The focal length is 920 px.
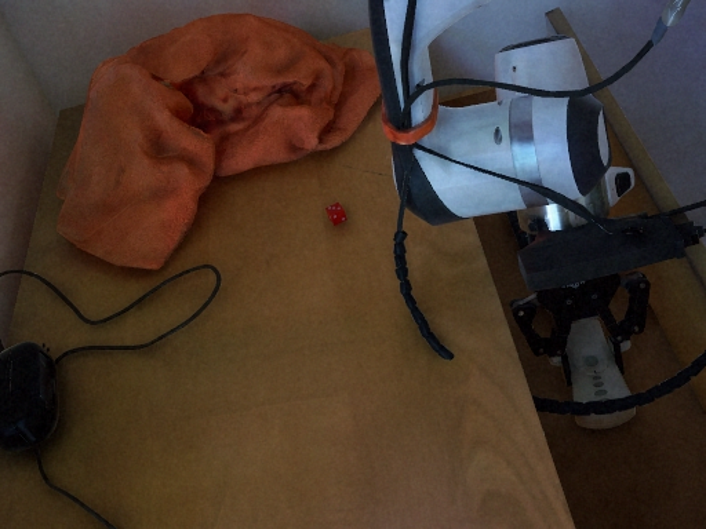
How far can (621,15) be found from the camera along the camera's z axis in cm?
129.2

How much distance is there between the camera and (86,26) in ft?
4.003

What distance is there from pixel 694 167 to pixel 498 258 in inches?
20.82

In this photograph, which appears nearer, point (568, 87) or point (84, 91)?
point (568, 87)

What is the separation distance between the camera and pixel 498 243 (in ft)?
3.825

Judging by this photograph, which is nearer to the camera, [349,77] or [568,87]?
[568,87]

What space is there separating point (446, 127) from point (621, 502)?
39.9 centimetres

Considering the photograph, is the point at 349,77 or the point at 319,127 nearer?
the point at 319,127

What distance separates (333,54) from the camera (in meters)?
1.065

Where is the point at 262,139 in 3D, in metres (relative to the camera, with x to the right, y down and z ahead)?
(-0.098, -0.136, 0.997)

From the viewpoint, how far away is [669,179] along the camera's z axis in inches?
59.16

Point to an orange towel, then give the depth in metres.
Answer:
(133, 216), 0.955 metres

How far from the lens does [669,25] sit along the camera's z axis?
531 mm

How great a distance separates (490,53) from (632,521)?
0.709m

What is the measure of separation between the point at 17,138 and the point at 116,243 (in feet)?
0.960

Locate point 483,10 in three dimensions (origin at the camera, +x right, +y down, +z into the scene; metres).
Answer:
(0.179, -0.350, 1.264)

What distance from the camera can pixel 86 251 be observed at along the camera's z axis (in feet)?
3.192

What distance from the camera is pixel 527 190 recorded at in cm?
75.9
